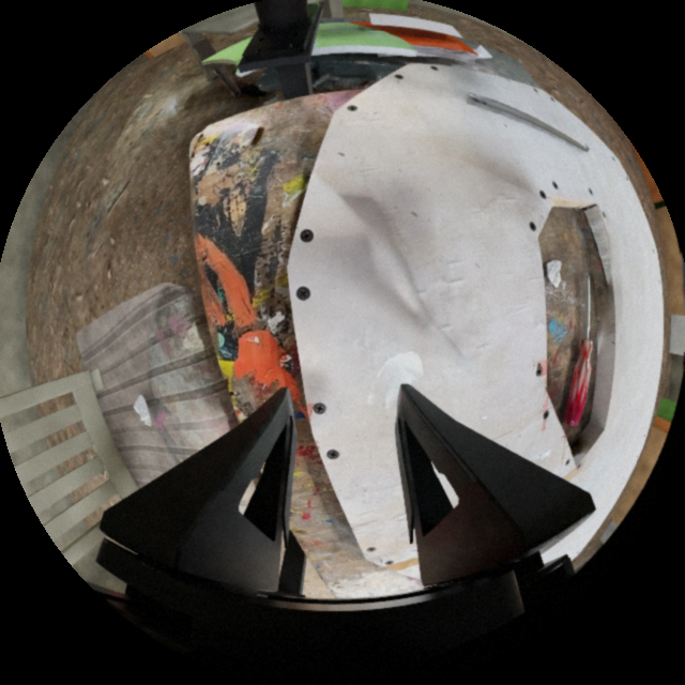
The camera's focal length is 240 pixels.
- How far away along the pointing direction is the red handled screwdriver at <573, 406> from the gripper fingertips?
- Approx. 33 mm.
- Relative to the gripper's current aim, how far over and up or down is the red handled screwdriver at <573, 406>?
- 250 mm right and 77 mm down should do it.
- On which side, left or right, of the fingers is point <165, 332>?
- My answer: left.
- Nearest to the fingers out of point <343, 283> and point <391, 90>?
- Pretty sure it's point <343, 283>.
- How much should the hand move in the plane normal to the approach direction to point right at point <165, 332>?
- The in-plane displacement from the gripper axis to point <165, 332> amounts to 234 mm left and 54 mm down.
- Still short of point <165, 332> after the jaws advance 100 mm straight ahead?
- yes
